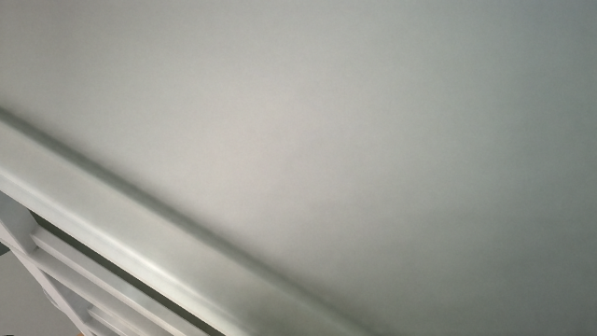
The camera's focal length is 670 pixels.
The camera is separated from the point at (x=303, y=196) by 7.2 inches.
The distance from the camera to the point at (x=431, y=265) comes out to 6.8 inches.
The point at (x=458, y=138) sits 7.6 inches from the camera.
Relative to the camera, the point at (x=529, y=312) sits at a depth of 6.6 inches.
